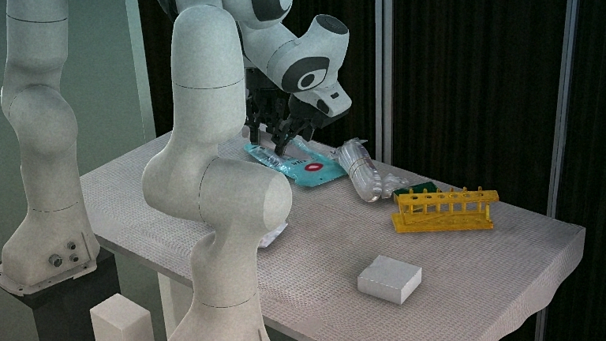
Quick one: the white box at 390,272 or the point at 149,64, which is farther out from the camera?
The point at 149,64
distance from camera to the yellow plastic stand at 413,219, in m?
About 1.98 metres
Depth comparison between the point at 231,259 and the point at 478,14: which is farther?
The point at 478,14
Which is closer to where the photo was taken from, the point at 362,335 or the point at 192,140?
The point at 192,140
